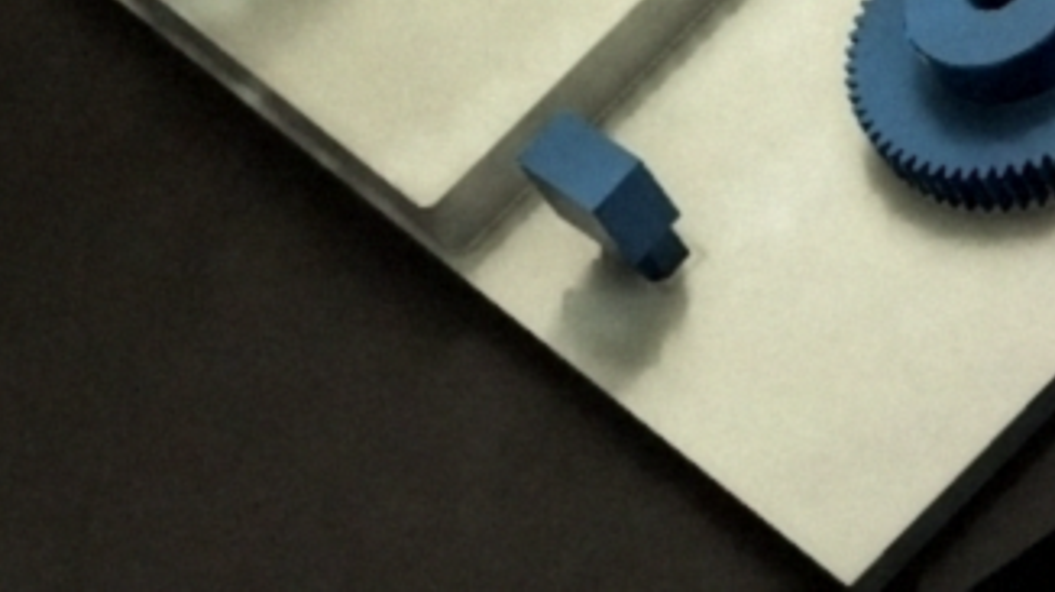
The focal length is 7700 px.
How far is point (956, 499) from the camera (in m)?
1.228
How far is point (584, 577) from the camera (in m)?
1.255
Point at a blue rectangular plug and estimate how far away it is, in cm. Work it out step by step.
Position in the image: (603, 208)
Endpoints: (540, 135), (682, 262)
Size in pixels = √((682 - 540)² + (262 - 135)²) = 191 px
True size ≈ 3.2 cm
Depth = focal length · true size / size in pixels = 7700 · 3.2 / 191 = 129.0 cm
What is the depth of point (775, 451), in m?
1.245
